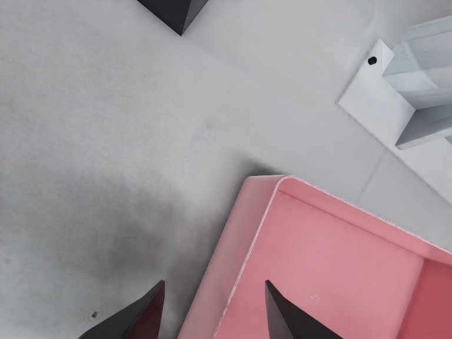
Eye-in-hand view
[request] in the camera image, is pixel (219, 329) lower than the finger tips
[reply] Yes.
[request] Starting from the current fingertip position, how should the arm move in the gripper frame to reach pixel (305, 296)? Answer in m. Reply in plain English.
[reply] 0.11 metres right, 0.08 metres down and 0.18 metres forward in the hand's frame.
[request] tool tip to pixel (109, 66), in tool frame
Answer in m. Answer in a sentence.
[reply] I'd say 0.12 metres left, 0.19 metres up and 0.11 metres forward.
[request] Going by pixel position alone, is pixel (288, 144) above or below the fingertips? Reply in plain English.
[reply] Pixel (288, 144) appears above the fingertips in the photo.
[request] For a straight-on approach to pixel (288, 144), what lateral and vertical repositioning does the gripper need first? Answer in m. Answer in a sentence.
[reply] Go 0.09 metres right and 0.11 metres up.
